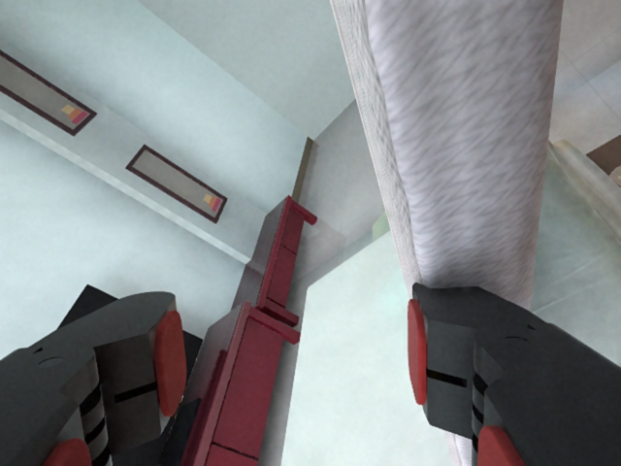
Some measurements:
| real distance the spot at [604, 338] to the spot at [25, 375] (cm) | 60.8 |
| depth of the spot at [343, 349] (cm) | 93.4 |
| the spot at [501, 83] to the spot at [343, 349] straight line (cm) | 89.4 |
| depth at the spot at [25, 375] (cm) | 10.0 |
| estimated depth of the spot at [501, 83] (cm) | 9.8 |
